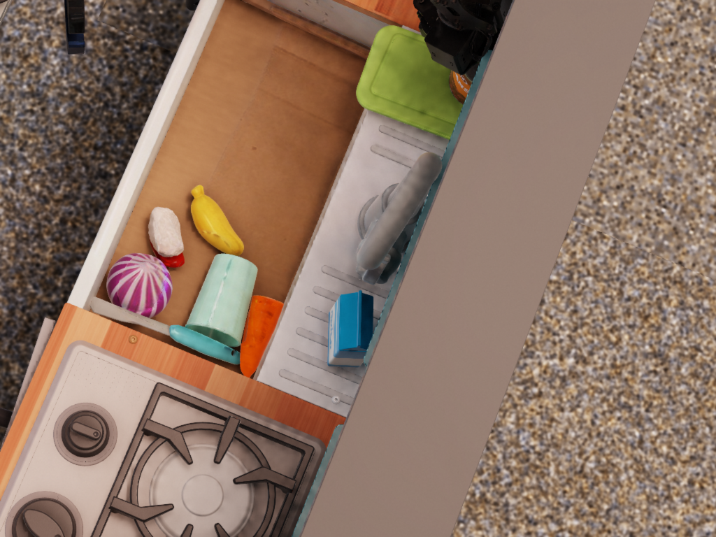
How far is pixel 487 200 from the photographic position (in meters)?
1.337

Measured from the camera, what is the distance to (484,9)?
168.6cm

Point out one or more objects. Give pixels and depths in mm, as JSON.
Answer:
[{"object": "tap spout", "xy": [424, 171], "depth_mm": 1643}, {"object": "mint green cup", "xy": [228, 277], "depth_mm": 1891}, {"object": "orange toy carrot", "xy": [270, 312], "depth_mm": 1898}, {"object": "utensil", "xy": [225, 351], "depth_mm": 1904}]

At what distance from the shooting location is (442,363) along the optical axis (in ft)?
4.311

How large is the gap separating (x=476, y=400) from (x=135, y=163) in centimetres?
62.5

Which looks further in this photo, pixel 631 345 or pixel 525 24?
pixel 631 345

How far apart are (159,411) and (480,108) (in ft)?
1.791

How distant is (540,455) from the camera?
2391mm

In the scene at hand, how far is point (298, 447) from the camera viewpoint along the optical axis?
1801 millimetres

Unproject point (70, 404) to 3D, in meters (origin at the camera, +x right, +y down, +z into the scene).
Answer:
(-0.222, 0.105, 1.794)

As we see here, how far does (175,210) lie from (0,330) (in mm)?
465

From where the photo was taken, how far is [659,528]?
239.2 cm

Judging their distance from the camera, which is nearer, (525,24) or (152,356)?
(525,24)

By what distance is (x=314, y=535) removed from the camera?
4.213 ft

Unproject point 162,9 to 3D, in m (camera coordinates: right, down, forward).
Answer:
(-0.205, -0.271, 2.435)

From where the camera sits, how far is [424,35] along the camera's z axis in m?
1.803

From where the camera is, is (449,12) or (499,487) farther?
(499,487)

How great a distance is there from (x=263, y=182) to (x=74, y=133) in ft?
1.601
